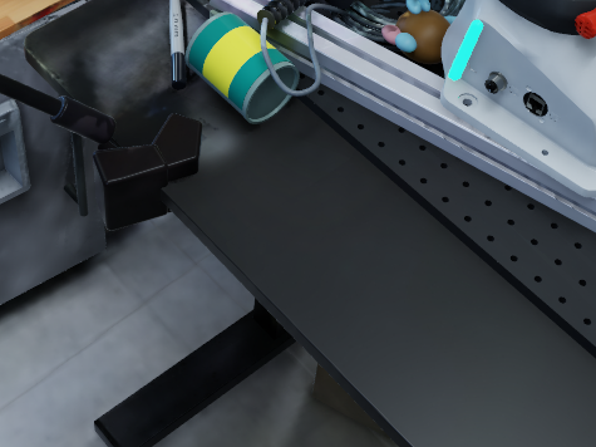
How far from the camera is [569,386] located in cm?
98.1

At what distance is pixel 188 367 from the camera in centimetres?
172.9

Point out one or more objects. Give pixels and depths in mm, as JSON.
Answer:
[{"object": "can", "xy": [223, 58], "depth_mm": 1070}]

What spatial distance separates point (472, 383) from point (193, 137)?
30.7cm

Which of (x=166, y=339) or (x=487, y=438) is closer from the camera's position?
(x=487, y=438)

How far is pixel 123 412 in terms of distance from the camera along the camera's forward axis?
1682 millimetres

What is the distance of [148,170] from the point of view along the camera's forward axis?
3.393 feet

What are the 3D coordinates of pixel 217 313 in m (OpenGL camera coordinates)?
(-0.117, -0.130, -1.826)

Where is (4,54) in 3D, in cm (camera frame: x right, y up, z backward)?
(-32.7, 18.7, -136.9)

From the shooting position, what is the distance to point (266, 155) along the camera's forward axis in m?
1.086

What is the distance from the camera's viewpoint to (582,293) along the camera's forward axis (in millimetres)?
1016

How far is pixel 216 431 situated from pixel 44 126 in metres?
0.494

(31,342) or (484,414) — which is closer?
(484,414)

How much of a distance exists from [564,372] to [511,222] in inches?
5.37

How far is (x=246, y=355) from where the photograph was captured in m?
1.747

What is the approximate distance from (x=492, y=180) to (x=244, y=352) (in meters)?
0.749

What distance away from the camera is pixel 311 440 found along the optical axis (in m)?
1.725
